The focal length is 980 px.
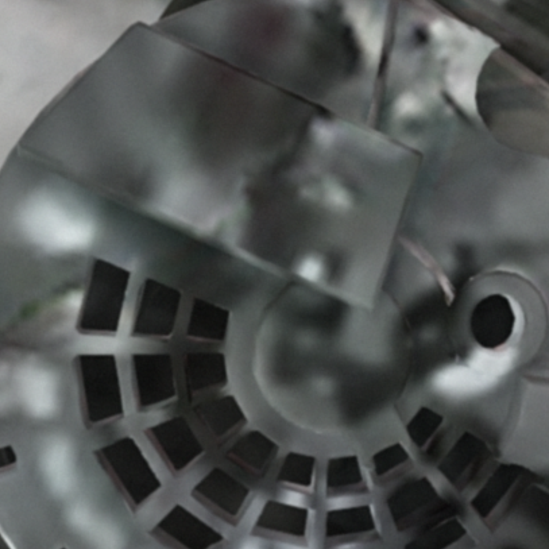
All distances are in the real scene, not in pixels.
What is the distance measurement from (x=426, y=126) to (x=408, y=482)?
0.179 ft

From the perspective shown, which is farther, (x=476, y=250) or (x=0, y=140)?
(x=0, y=140)

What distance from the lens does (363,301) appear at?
13.8cm

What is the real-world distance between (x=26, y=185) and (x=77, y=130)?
0.52 inches

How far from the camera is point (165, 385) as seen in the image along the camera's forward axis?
0.167 meters

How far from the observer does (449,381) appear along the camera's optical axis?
0.481ft

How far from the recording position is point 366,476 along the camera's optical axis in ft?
0.480

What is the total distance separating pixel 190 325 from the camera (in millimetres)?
167

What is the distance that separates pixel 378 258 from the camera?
0.137 metres

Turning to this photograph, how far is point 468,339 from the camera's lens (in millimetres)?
145

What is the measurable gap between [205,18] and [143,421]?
5.9 cm

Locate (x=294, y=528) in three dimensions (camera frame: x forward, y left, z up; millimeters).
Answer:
(170, -4, -44)

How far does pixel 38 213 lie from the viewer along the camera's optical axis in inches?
5.57

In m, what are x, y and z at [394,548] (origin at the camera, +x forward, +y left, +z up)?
(0.147, -0.018, -0.042)

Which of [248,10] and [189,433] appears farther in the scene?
[189,433]

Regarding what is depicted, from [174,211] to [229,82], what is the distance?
19 mm

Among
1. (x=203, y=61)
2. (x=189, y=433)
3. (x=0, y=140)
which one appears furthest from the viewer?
(x=0, y=140)
